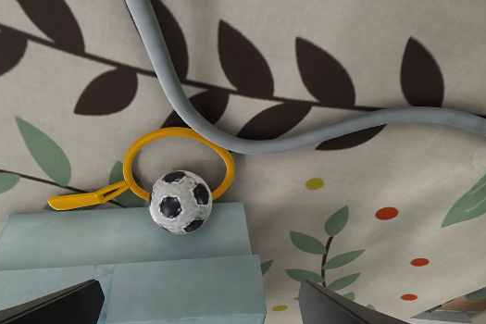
The lateral correction needed for the orange ring is to the left.
Relative to my fingers, the grey power cable is on my left.
The side offset from the fingertips to the surface at <468, 51> works out to 117 mm right.
